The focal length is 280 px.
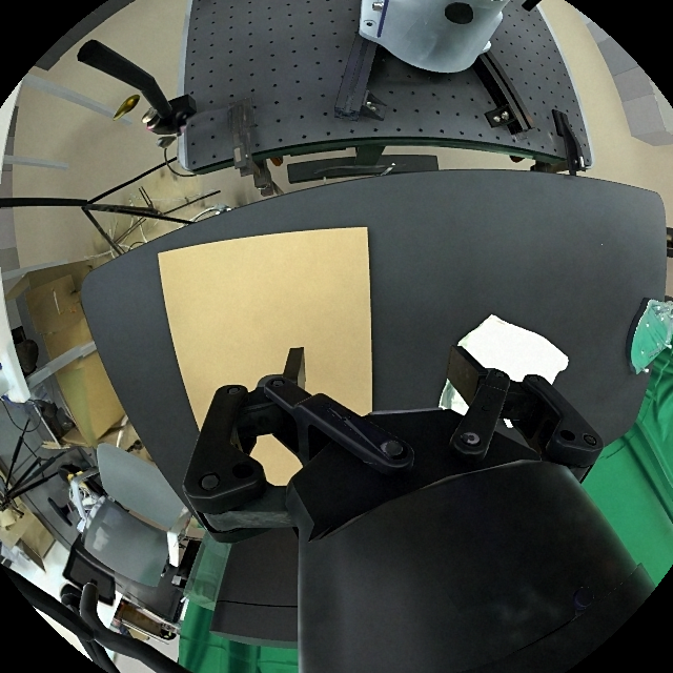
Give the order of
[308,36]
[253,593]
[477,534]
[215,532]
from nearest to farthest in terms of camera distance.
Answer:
[477,534]
[215,532]
[308,36]
[253,593]

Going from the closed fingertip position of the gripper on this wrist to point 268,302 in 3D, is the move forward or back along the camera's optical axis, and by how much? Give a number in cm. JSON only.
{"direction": "forward", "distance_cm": 19.2}

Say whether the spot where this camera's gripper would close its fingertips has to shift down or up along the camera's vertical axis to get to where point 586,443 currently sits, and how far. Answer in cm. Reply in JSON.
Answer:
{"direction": "down", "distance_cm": 2.8}

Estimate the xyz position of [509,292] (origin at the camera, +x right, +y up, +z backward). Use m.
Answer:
(0.260, 0.065, -0.362)

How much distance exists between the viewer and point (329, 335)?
37.8 cm

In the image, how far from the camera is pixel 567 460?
6.7cm

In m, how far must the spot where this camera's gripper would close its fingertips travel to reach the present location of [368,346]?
0.211

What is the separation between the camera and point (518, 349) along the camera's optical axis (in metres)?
0.370

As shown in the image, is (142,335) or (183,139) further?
(142,335)

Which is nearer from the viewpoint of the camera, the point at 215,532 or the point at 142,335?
the point at 215,532

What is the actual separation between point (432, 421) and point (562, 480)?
0.059 m

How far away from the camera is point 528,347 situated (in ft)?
1.210

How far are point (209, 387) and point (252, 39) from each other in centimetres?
54.2

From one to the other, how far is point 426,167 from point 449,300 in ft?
2.597

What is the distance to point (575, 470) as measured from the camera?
6.6cm

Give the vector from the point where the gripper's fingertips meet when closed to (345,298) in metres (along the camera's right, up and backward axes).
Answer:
(-0.013, 0.059, -0.189)

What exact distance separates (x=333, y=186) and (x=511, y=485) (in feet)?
1.165

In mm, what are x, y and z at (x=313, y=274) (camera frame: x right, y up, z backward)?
(-29, 78, -351)

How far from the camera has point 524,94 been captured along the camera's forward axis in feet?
0.813

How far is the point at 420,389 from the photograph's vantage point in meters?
0.411

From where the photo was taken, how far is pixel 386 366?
398 millimetres

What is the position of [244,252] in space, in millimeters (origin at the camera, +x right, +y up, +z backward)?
(-120, 109, -341)

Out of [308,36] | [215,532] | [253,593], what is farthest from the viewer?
[253,593]

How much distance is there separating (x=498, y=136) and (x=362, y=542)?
0.458 metres

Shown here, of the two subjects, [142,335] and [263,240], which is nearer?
[263,240]

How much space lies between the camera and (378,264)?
0.351 metres

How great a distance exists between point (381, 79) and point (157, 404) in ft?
2.033
